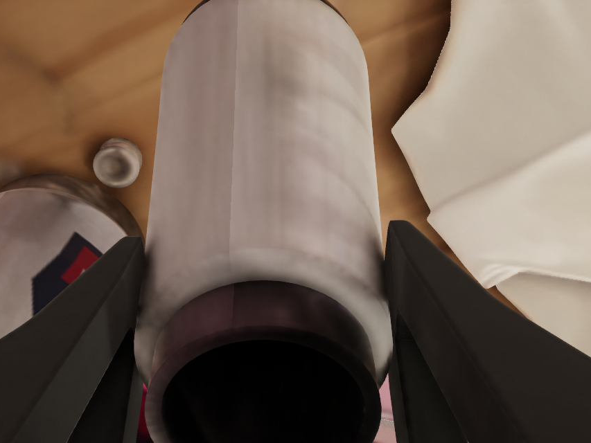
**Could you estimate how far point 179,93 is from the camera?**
158 mm

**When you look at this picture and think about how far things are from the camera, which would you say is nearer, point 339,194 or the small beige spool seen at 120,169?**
point 339,194

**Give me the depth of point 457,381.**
85 mm

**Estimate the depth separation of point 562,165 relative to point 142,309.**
188 mm

